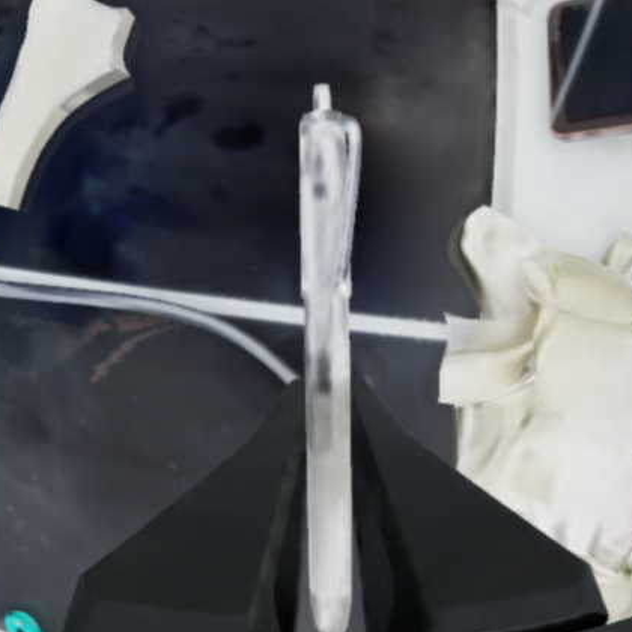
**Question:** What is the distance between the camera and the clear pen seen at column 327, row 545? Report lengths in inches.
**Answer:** 4.4in

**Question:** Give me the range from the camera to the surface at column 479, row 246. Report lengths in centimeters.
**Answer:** 18.8cm

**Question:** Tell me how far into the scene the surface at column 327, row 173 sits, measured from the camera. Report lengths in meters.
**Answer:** 0.110m

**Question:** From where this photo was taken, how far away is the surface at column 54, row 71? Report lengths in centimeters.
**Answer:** 18.6cm

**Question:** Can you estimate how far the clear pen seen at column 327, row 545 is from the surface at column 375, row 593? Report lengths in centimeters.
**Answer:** 2.6cm

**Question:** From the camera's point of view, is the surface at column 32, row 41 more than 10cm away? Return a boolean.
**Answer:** True

